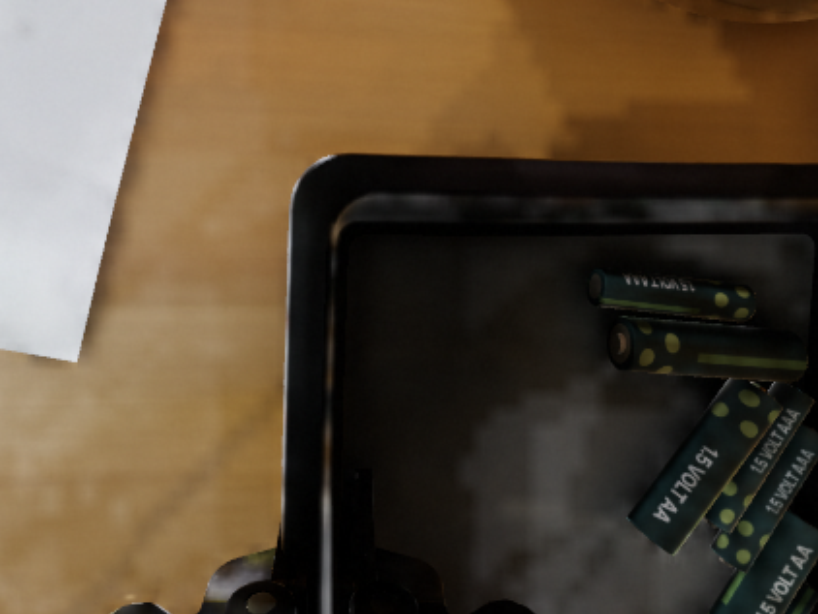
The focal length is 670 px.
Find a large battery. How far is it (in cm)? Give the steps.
Position in the image: (710, 359)
Edges: (607, 342), (808, 356)
Size in the image = √((808 - 607)² + (356 - 342)²) = 201 px
Actual size ≈ 5.2 cm
Depth = focal length · actual size / size in the image = 670 · 5.2 / 201 = 17.3 cm
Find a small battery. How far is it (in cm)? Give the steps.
Position in the image: (723, 301)
Edges: (587, 285), (755, 304)
Size in the image = √((755 - 587)² + (304 - 285)²) = 169 px
Actual size ≈ 4.4 cm
Depth = focal length · actual size / size in the image = 670 · 4.4 / 169 = 17.4 cm
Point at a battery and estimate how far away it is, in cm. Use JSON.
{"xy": [751, 597], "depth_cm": 18.3}
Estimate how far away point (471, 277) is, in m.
0.177
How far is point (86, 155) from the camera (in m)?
0.183
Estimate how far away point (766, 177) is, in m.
0.135
